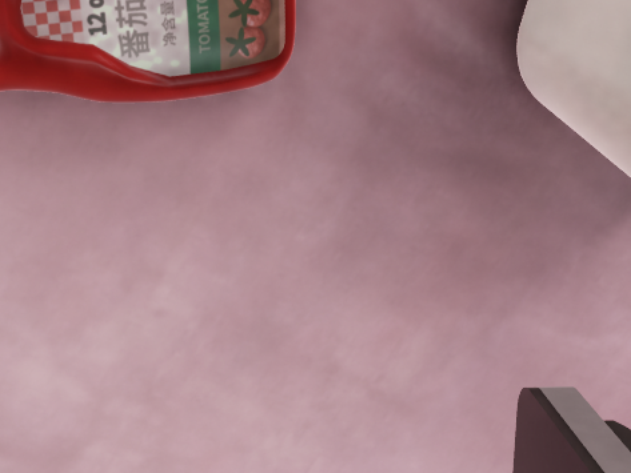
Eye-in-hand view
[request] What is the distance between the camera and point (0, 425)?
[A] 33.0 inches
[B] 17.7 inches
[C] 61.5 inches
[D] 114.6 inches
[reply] B
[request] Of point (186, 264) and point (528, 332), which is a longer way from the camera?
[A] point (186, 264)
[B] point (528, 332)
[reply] B
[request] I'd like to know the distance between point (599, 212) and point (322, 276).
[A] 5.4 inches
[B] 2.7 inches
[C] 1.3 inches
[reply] A
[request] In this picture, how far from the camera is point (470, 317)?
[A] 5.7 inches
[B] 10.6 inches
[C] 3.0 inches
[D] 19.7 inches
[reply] D
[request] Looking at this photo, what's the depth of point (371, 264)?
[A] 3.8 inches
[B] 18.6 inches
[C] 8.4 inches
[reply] B
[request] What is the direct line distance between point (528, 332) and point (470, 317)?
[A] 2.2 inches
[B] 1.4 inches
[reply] B
